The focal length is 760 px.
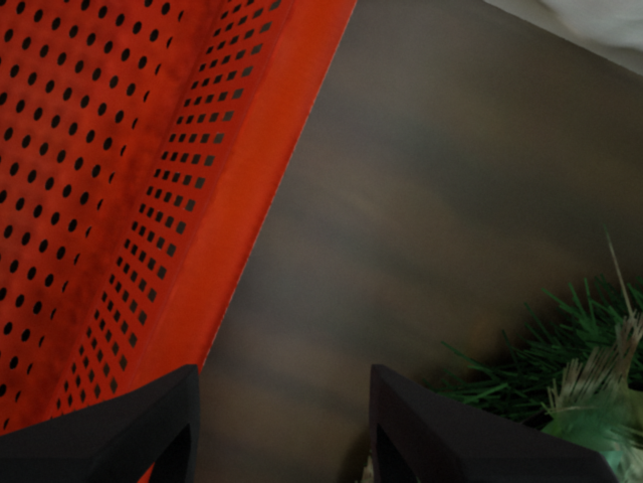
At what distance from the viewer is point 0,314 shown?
285 millimetres

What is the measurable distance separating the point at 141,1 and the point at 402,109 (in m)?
0.114

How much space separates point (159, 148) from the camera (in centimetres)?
29.0

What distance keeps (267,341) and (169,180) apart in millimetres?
93

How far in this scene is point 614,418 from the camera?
0.269 metres

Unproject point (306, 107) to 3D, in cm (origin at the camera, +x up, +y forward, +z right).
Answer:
(3.7, 20.8, -0.4)

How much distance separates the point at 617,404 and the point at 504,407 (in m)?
0.063

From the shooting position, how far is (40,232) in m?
0.286

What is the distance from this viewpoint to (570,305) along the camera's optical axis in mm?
342

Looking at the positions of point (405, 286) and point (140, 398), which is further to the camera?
point (405, 286)

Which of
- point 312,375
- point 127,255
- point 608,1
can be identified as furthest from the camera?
point 312,375

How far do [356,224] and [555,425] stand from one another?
11.1cm

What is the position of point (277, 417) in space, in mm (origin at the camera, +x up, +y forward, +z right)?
(-74, 321, -19)

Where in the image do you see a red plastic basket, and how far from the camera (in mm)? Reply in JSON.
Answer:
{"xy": [208, 262], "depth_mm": 205}

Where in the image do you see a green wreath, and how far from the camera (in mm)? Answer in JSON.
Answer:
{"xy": [624, 423], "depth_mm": 267}

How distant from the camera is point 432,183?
12.85 inches

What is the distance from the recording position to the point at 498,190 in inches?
13.07

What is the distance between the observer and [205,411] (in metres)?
0.316

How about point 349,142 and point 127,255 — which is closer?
point 127,255
